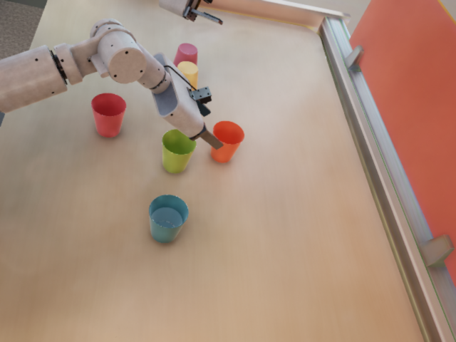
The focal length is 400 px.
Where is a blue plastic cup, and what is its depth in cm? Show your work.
Pixel: (167, 220)
Edges: (168, 194), (168, 242)
Size in pixels = 242 - 194 = 48 px
True size ≈ 9.9 cm
Distance = focal length × true size / size in pixels = 400 × 9.9 / 48 = 82.5 cm
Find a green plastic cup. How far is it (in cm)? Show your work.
Pixel: (172, 149)
Edges: (162, 145), (189, 158)
Size in pixels = √((189 - 162)² + (158 - 145)²) = 30 px
True size ≈ 6.8 cm
Distance = focal length × true size / size in pixels = 400 × 6.8 / 30 = 90.7 cm
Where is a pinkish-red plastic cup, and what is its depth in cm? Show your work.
Pixel: (108, 115)
Edges: (108, 93), (108, 137)
Size in pixels = 137 - 93 = 44 px
True size ≈ 10.1 cm
Distance = focal length × true size / size in pixels = 400 × 10.1 / 44 = 91.8 cm
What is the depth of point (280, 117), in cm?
114.8
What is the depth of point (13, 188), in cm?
81.5
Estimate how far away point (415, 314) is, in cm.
89.4
